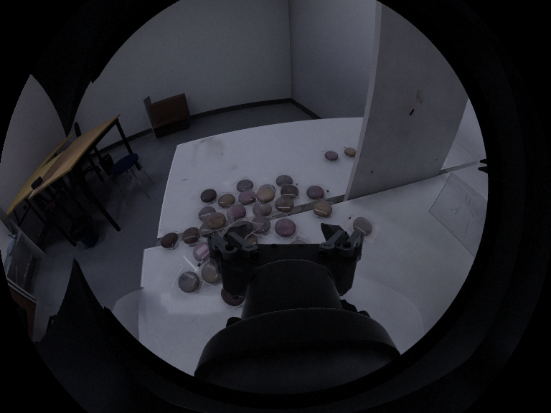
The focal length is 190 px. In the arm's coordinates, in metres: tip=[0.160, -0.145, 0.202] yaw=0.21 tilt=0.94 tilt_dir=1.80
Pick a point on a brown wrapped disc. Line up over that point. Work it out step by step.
Brown wrapped disc: pixel (164, 245)
Going straight down, the gripper lands at: (284, 274)
Gap right in the picture ~ -0.266 m
Gap up in the picture ~ 0.047 m
Picture right, in the arm's axes = (cos(yaw), sin(yaw)) = (cos(0.21), sin(0.21)) = (0.978, 0.208)
Picture up, in the arm's axes = (-sin(yaw), cos(yaw)) = (-0.208, 0.978)
Move = gap right * picture right + gap up * picture up = -0.266 * (0.978, 0.208) + 0.047 * (-0.208, 0.978) = (-0.270, -0.009) m
Target = tip + move = (0.160, -0.145) + (-0.270, -0.009) = (-0.110, -0.154) m
Length of the move = sqrt((-0.270)**2 + (-0.009)**2) = 0.270 m
Lined up before the move (within 0.02 m)? 0.270 >= 0.02, so no
